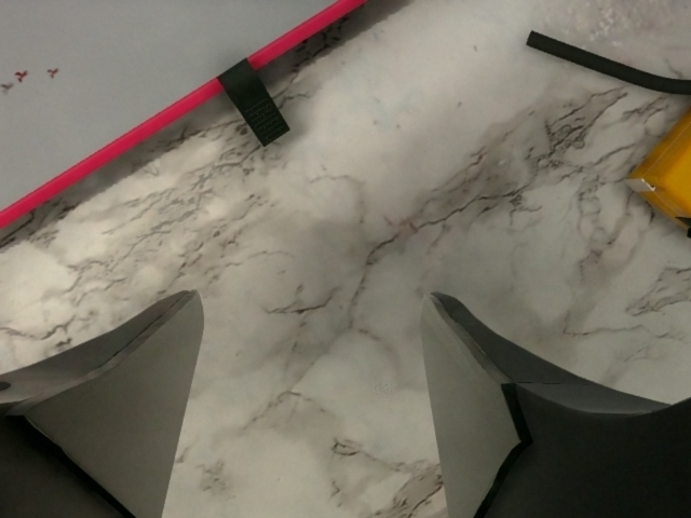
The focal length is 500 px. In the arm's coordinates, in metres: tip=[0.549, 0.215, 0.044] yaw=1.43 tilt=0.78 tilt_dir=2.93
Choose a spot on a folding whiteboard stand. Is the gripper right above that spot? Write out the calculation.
Folding whiteboard stand: at (247, 79)
Going straight down, the gripper lands at: (310, 254)
Error right in the image ≈ -0.022 m
Error up in the image ≈ 0.066 m
Image right, in the arm's axes = (cos(yaw), sin(yaw)) = (cos(1.43), sin(1.43)) = (0.140, 0.990)
Image up, in the arm's axes = (-sin(yaw), cos(yaw)) = (-0.990, 0.140)
Move = error right × image right + error up × image up = -0.022 × (0.140, 0.990) + 0.066 × (-0.990, 0.140) = (-0.068, -0.013) m
New position = tip + move = (0.549, 0.215) + (-0.068, -0.013) = (0.481, 0.202) m
Distance to move = √((-0.068)² + (-0.013)²) = 0.069 m
Lined up (within 0.02 m)? 0.069 ≥ 0.02, so no
